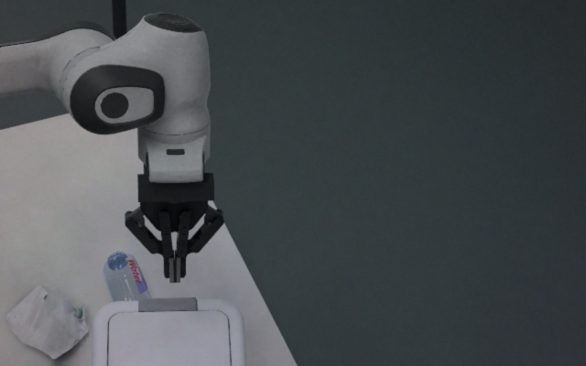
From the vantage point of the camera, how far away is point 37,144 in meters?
2.49

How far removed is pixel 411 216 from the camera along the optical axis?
11.296 ft

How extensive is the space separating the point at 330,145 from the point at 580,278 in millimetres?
704

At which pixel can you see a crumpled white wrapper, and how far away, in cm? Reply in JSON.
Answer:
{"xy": [54, 316], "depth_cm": 220.0}

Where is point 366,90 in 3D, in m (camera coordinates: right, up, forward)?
(0.193, 0.243, 3.741)

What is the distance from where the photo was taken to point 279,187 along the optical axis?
11.431 ft

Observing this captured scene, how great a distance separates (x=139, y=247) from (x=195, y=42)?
73.9cm

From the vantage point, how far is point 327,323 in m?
3.21

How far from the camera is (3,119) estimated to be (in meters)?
3.59

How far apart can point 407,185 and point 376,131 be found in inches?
7.77

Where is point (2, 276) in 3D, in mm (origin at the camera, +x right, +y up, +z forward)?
(-464, -150, 2284)

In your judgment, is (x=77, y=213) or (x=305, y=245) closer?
(x=77, y=213)

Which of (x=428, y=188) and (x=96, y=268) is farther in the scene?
(x=428, y=188)

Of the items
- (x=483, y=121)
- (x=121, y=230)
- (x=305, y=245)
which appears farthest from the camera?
(x=483, y=121)

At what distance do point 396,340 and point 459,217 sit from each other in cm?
41.6

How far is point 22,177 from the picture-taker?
2434 mm

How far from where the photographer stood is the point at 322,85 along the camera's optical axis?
12.281 ft

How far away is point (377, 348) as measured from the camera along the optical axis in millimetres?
3166
